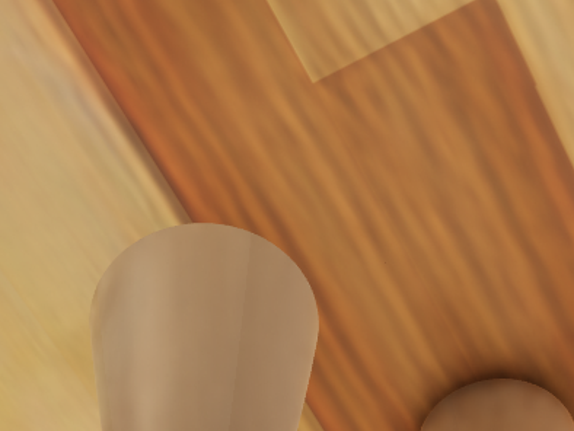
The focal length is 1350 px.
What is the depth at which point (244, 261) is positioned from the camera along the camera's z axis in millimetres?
133

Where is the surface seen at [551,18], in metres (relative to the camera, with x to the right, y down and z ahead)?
(0.040, -0.030, 0.207)

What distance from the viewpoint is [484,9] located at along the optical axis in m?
0.21

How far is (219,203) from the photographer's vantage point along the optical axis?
0.22 m

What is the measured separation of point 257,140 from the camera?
0.705 ft

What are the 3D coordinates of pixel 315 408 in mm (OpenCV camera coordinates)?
(5, 34, 236)

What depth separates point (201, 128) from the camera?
21.4 centimetres

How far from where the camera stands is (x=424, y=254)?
0.22 m

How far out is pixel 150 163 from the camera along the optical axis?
216 mm

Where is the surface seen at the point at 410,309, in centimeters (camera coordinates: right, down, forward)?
(2.1, 1.6, 22.8)

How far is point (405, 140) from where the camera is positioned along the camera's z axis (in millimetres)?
215

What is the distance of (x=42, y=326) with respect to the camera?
0.750ft

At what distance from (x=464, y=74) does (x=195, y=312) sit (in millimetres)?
98
